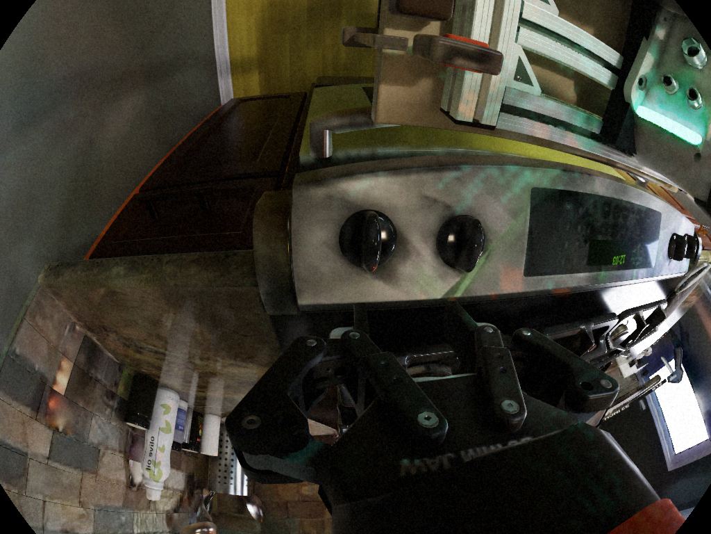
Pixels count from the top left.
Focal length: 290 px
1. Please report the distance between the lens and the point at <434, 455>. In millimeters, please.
61 millimetres
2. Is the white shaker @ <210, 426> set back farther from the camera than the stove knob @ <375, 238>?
Yes
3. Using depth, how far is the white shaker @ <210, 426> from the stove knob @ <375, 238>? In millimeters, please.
568 millimetres
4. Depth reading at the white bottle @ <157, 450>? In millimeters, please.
317 millimetres
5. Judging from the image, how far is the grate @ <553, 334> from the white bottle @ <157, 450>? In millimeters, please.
603 millimetres
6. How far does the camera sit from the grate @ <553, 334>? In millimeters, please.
292 millimetres
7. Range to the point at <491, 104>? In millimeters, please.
183 millimetres
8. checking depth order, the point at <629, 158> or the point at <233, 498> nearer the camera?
The point at <629, 158>
